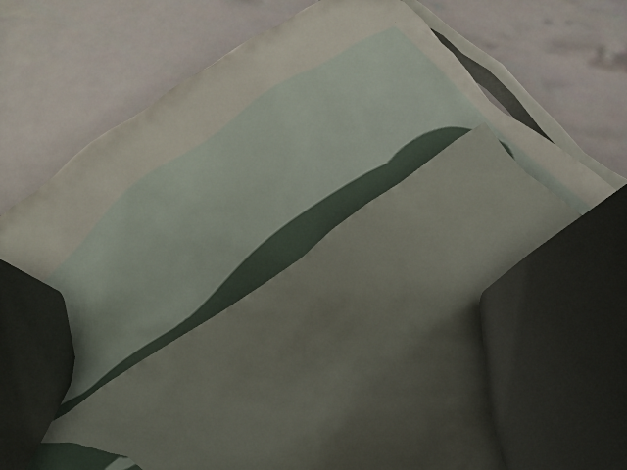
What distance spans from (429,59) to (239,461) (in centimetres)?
6.2

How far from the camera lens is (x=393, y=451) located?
0.072m

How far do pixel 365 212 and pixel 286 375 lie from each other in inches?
0.90

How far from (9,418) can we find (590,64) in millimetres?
133

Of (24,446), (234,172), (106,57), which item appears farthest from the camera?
(106,57)

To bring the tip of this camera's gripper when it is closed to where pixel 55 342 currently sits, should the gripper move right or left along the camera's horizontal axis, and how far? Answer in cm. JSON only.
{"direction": "left", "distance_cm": 2.5}

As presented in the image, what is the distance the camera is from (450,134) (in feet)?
0.305

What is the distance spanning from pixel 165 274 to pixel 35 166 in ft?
0.227

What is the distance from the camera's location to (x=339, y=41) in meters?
0.099

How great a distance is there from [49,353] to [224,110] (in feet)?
0.133

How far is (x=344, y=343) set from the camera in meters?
0.077

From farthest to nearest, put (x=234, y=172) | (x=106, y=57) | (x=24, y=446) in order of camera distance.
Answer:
1. (x=106, y=57)
2. (x=234, y=172)
3. (x=24, y=446)

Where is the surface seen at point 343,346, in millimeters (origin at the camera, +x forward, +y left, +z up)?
(77, -3, -13)

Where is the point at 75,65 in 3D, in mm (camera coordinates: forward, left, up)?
(150, 54, 39)

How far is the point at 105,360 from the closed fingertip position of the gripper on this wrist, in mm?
21

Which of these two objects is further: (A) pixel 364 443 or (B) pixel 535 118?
(B) pixel 535 118

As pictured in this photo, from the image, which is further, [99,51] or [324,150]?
[99,51]

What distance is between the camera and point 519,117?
0.346 ft

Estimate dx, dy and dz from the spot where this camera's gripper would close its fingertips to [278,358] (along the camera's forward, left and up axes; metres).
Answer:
(-0.002, -0.001, -0.003)

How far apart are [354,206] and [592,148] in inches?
2.86

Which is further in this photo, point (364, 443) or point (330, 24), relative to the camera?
point (330, 24)

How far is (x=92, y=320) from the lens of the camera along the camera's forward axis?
84 millimetres

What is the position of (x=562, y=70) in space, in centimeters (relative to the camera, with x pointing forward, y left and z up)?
(14.5, -5.5, 3.6)

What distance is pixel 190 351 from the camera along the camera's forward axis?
0.264 ft

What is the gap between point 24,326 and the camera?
68mm

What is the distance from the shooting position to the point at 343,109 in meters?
0.094

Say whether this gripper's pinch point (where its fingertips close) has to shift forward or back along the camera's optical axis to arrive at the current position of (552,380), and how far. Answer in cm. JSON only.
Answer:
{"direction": "back", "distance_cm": 2.4}
